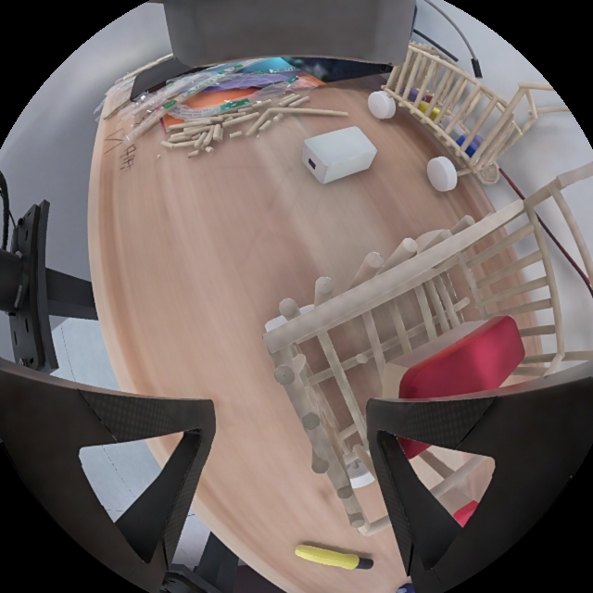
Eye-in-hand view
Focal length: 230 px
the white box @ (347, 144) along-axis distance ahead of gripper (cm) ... 5.7
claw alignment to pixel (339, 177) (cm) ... 3.6 to the right, 13.8 up
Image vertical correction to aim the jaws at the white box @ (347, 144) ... up
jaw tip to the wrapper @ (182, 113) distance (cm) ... 26.6
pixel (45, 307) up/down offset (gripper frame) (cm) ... 3.5 up
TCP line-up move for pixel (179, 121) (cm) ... 11.4 to the left, 22.1 up
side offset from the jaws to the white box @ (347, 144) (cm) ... 4.0 to the right
